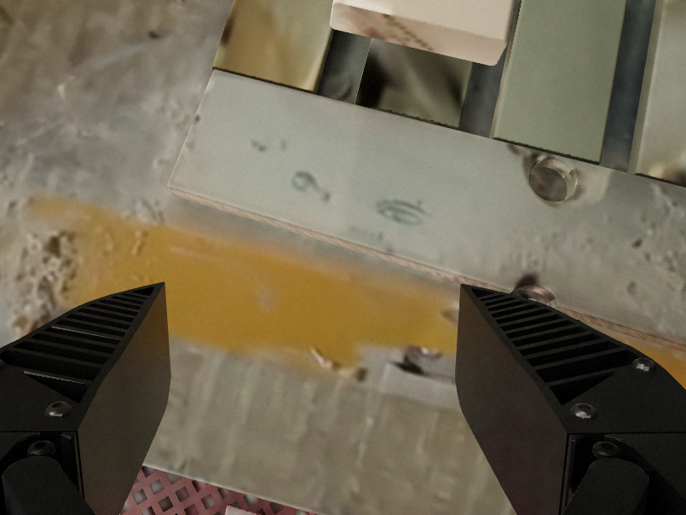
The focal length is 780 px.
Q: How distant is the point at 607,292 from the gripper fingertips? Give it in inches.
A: Approximately 7.4 in.
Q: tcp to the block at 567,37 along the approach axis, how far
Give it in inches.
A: Something like 7.7 in.
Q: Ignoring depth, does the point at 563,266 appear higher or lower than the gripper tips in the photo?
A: The point at 563,266 is higher in the photo.
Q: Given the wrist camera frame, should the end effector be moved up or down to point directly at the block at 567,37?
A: That's a move up.
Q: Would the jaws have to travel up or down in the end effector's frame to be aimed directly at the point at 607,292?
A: It's down in the gripper's frame.
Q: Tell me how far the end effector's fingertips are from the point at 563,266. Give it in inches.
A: Roughly 7.0 in.
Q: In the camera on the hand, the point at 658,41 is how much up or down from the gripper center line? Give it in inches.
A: 2.1 in up.
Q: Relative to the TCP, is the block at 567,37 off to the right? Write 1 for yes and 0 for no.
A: 1
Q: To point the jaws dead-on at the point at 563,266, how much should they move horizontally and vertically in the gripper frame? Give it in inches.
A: It's 4.2 in right and 1.3 in down in the gripper's frame.
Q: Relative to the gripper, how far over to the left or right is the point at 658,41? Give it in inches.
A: 6.3 in right or so.
